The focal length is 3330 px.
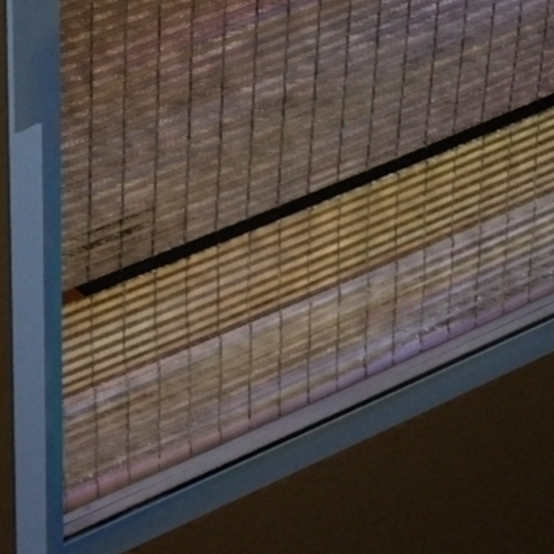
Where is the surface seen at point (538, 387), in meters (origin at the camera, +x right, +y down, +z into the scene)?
(0.378, 0.159, 4.813)

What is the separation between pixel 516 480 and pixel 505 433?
10.8 centimetres

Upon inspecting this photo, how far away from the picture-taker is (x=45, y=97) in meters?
3.898

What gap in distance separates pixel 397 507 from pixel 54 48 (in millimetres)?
1138

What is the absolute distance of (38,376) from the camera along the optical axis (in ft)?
13.543

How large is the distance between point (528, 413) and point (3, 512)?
0.945 m

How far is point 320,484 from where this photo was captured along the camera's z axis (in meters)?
4.600

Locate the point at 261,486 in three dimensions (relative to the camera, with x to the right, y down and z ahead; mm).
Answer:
(-20, 284, 4518)

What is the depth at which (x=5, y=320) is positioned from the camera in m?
4.044

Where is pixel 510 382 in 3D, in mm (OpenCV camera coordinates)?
(333, 150, 4762)

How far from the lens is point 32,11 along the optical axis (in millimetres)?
3817

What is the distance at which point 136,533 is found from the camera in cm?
439.9

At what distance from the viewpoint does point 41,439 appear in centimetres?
418.8

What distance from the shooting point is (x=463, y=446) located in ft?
15.638

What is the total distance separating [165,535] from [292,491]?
21.3 centimetres

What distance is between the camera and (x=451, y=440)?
186.70 inches

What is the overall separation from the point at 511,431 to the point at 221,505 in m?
0.543
